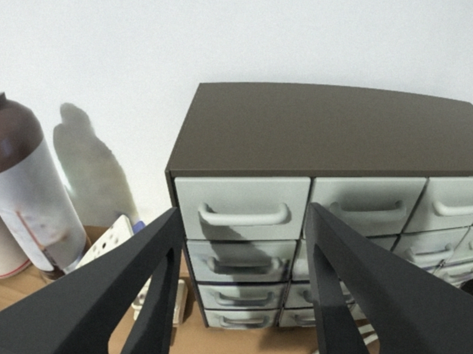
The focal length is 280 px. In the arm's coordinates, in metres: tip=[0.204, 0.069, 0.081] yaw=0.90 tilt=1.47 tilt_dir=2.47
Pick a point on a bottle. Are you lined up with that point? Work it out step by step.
Bottle: at (30, 216)
Where the gripper would land if lowered vertically: (244, 343)
Gap right in the image ≈ -0.163 m
Gap up in the image ≈ 0.044 m
Image right, in the arm's axes = (cos(yaw), sin(yaw)) = (cos(0.90), sin(0.90)) = (0.622, 0.783)
Image up, in the arm's axes = (-sin(yaw), cos(yaw)) = (-0.783, 0.622)
Move = gap right × image right + gap up × image up = -0.163 × (0.622, 0.783) + 0.044 × (-0.783, 0.622) = (-0.136, -0.100) m
Target = tip + move = (0.204, 0.069) + (-0.136, -0.100) = (0.068, -0.031) m
Distance to move = √((-0.136)² + (-0.100)²) = 0.169 m
Lined up (within 0.02 m)? 0.169 ≥ 0.02, so no
